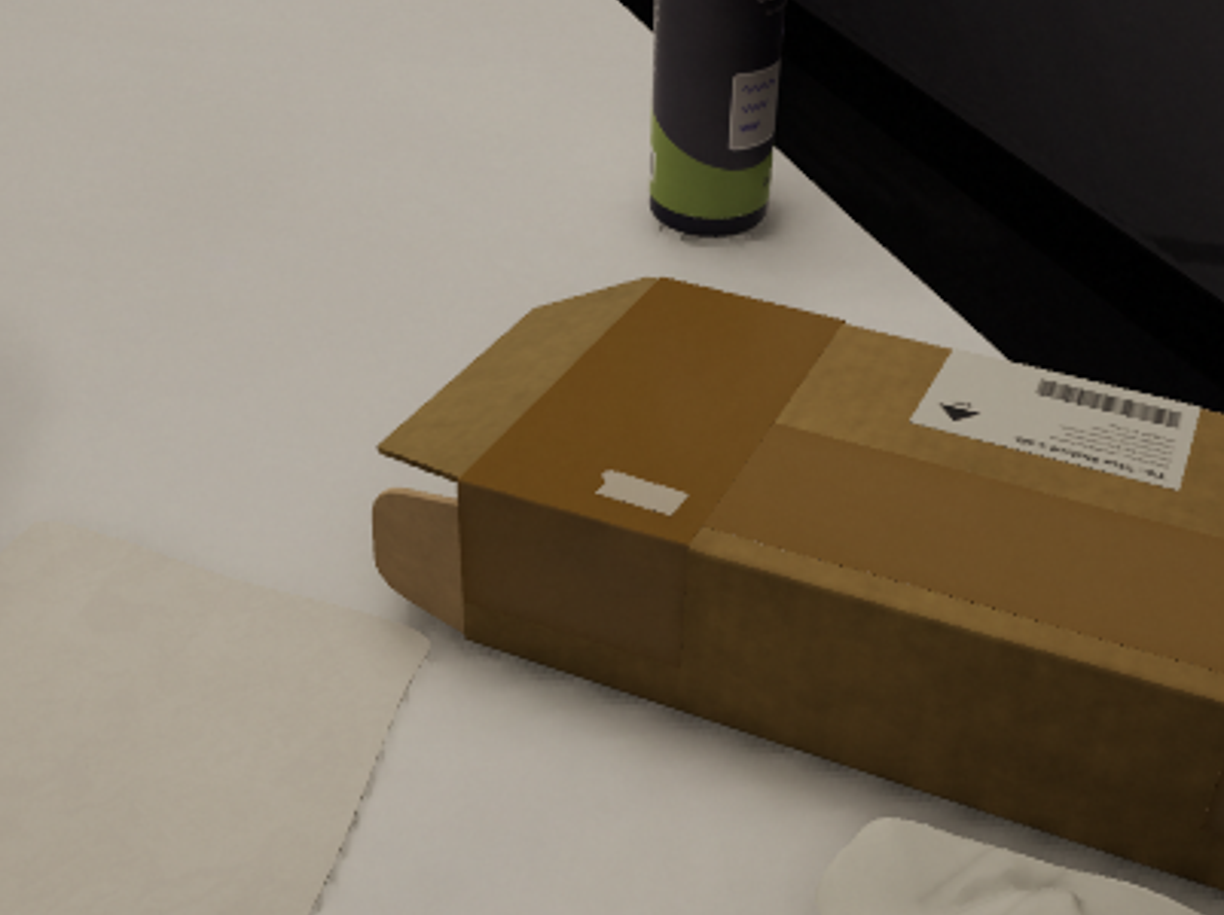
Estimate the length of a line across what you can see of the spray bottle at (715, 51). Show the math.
True size ≈ 4.9 cm
Endpoints: (653, 47), (781, 56)
Size in the image = √((781 − 653)² + (56 − 47)²) = 128 px
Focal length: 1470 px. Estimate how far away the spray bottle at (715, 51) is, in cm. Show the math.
Depth = focal length × true size ÷ size in the image = 1470 × 4.9 ÷ 128 = 56.3 cm
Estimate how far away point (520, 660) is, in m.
0.394
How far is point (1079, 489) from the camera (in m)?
0.384
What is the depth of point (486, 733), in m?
0.372
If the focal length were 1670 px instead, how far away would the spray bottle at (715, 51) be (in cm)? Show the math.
Depth = focal length × true size ÷ size in the image = 1670 × 4.9 ÷ 128 = 63.9 cm
